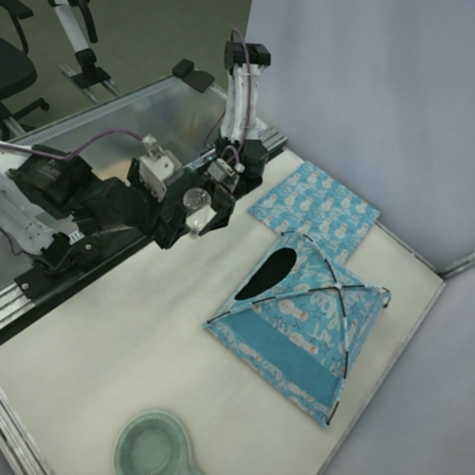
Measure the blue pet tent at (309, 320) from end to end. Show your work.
Real size ≈ 34.0 cm
Endpoints: (249, 271), (356, 359)
Apparent size = √((356 − 249)² + (359 − 271)²) = 139 px
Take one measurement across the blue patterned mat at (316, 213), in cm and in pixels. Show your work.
Real size ≈ 33.7 cm
Endpoints: (277, 185), (358, 243)
Apparent size = √((358 − 277)² + (243 − 185)²) = 100 px
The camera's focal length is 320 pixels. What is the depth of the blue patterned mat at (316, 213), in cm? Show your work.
Distance from the camera = focal length × real size ÷ apparent size = 320 × 33.7 ÷ 100 = 107.8 cm
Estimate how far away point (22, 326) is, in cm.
79.3
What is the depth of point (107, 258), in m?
0.896
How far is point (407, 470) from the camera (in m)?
0.530
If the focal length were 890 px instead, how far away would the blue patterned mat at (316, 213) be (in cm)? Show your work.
Distance from the camera = focal length × real size ÷ apparent size = 890 × 33.7 ÷ 100 = 299.9 cm
